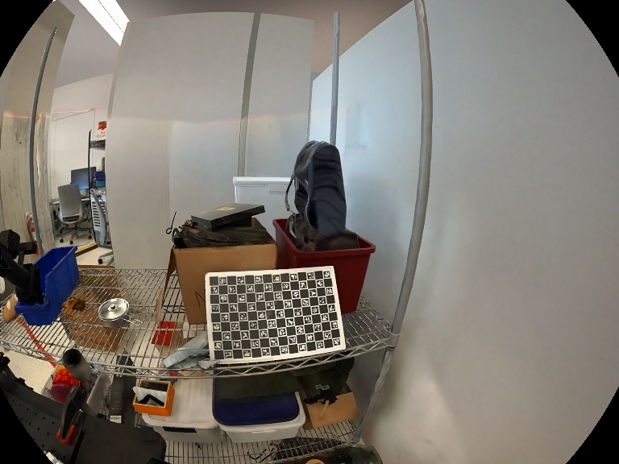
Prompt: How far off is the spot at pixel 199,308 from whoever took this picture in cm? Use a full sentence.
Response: The distance from the camera to the spot at pixel 199,308 is 52.6 cm.

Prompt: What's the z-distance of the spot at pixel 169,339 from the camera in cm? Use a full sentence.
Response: In this image, the depth of the spot at pixel 169,339 is roughly 72.3 cm.

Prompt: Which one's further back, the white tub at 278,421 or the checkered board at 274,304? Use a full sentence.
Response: Of the white tub at 278,421 and the checkered board at 274,304, the more remote from the camera is the white tub.

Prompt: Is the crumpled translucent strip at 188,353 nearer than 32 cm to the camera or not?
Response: no

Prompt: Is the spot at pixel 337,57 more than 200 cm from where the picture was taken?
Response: no

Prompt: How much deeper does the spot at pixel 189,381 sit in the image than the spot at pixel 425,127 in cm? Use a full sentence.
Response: Subtracting the depth of the spot at pixel 425,127 from that of the spot at pixel 189,381 gives 33.1 cm.

